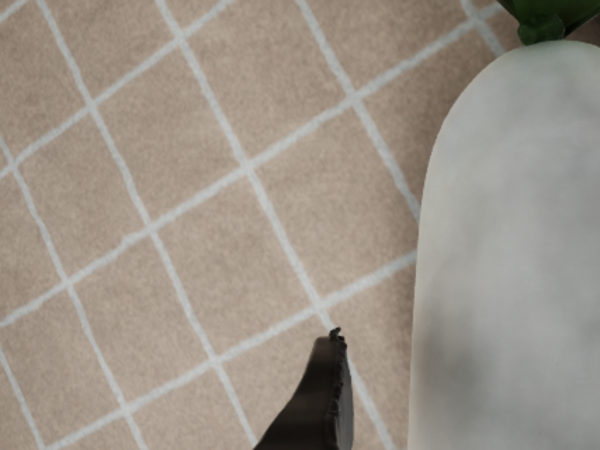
From the camera's point of view, is the spot at column 257, row 359 or the spot at column 493, row 408 farther away? Use a full sentence.

In this photo, of the spot at column 493, row 408 and the spot at column 257, row 359, the more distant one is the spot at column 257, row 359.

distance from camera to the spot at column 104, row 294? Use a full sentence.

The depth of the spot at column 104, row 294 is 20.2 cm.

Can you tell if the spot at column 517, row 255 is closer to the camera than the spot at column 455, row 55? Write 1 for yes and 0 for no.

1

Is the spot at column 361, row 62 nearer the camera than the spot at column 66, row 293 is? Write 1 for yes and 0 for no.

1

how far is the spot at column 257, row 359 from the spot at column 493, row 408 in real life
Use a full sentence.

A string stretched from the spot at column 493, row 408 to the spot at column 257, row 359 would measure 8.7 cm.

I want to know how far the spot at column 361, row 62 is from the spot at column 517, row 255. Use a full sentence.

The real-world distance between the spot at column 361, row 62 and the spot at column 517, row 255 is approximately 8.4 cm.

